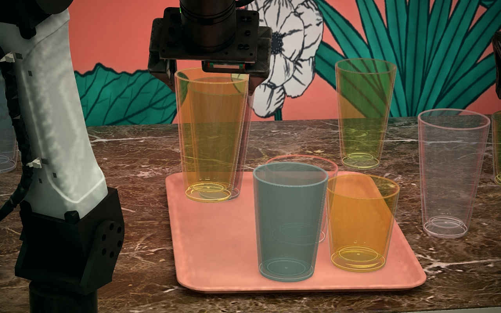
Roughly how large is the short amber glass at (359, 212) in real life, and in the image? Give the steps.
Physical span ~ 11.5 cm
Edge pixels: (351, 271), (365, 174)
Span in the image = sqrt((365 - 351)**2 + (271 - 174)**2) = 98 px
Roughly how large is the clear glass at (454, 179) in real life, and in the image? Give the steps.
Physical span ~ 15.5 cm
Edge pixels: (454, 108), (454, 238)
Span in the image = 238 - 108 = 130 px
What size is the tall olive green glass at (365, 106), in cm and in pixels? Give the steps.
Physical span ~ 15.4 cm
Edge pixels: (365, 57), (365, 169)
Span in the image = 169 - 57 = 112 px
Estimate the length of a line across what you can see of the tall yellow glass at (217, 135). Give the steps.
Physical span ~ 6.9 cm
Edge pixels: (178, 133), (241, 137)
Span in the image = sqrt((241 - 178)**2 + (137 - 133)**2) = 63 px
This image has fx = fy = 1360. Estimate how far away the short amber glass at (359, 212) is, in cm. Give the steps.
Distance from the camera = focal length * physical span / span in the image = 1360 * 11.5 / 98 = 159.6 cm
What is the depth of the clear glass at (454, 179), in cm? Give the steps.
Distance from the camera = focal length * physical span / span in the image = 1360 * 15.5 / 130 = 162.2 cm
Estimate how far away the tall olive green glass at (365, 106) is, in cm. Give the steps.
Distance from the camera = focal length * physical span / span in the image = 1360 * 15.4 / 112 = 187.0 cm
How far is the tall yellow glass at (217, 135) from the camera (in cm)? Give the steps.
Distance from the camera = focal length * physical span / span in the image = 1360 * 6.9 / 63 = 149.0 cm
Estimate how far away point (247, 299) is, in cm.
142.1
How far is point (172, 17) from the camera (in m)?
1.447
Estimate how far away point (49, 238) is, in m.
1.226
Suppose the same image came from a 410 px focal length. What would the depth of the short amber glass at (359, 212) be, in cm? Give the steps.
Distance from the camera = focal length * physical span / span in the image = 410 * 11.5 / 98 = 48.1 cm
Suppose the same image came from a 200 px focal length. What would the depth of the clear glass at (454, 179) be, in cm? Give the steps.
Distance from the camera = focal length * physical span / span in the image = 200 * 15.5 / 130 = 23.8 cm
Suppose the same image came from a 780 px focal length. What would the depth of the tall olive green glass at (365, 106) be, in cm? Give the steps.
Distance from the camera = focal length * physical span / span in the image = 780 * 15.4 / 112 = 107.2 cm
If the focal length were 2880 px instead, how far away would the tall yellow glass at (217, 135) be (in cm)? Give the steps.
Distance from the camera = focal length * physical span / span in the image = 2880 * 6.9 / 63 = 315.4 cm
